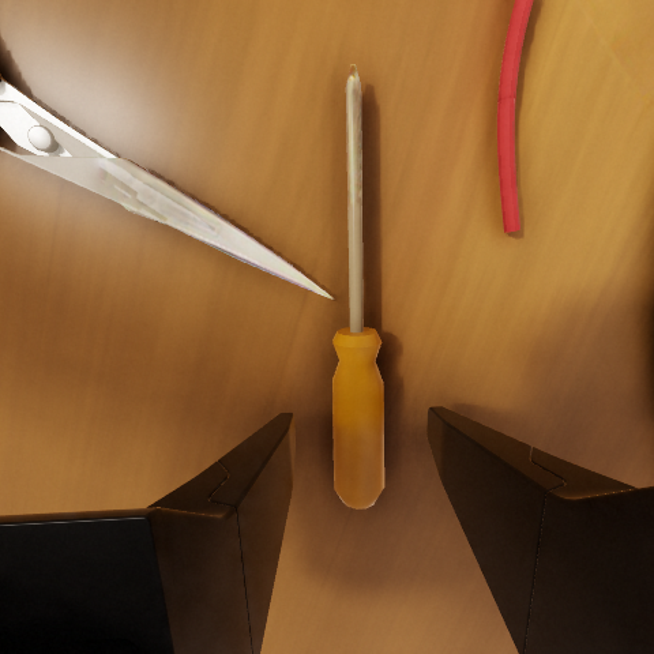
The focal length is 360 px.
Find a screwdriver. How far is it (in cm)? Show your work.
Location: (359, 442)
Endpoints: (358, 72), (358, 509)
Size in pixels = 509 − 72 = 437 px
Physical size ≈ 12.3 cm
Distance from the camera = focal length × physical size / size in pixels = 360 × 12.3 / 437 = 10.1 cm
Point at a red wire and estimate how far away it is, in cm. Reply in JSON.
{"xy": [503, 151], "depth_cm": 10.1}
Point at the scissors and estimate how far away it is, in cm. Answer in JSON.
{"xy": [7, 105], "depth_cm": 9.4}
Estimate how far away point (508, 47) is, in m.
0.09
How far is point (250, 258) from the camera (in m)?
0.10
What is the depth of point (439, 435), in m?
0.10
